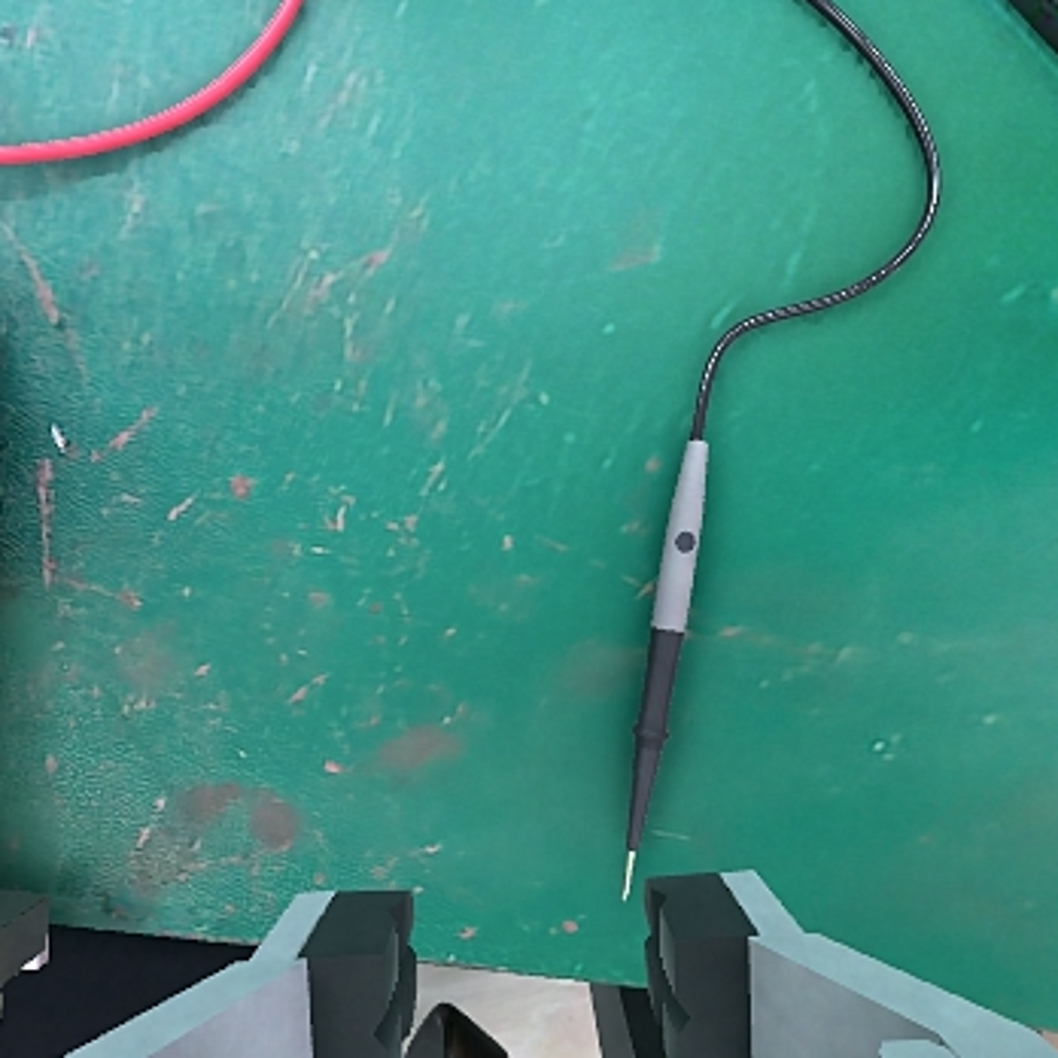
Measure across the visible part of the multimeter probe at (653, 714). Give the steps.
True size ~ 13.5 cm
Endpoints: (623, 899), (698, 441)
Size in pixels = sqrt((698 - 623)**2 + (899 - 441)**2) = 464 px
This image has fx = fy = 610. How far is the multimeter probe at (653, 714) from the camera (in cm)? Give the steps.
Distance from the camera = focal length * true size / size in pixels = 610 * 13.5 / 464 = 17.7 cm
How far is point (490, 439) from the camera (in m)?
0.18
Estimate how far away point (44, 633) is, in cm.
18.0
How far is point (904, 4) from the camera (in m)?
0.18
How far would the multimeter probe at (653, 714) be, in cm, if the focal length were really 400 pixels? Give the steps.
Distance from the camera = focal length * true size / size in pixels = 400 * 13.5 / 464 = 11.6 cm
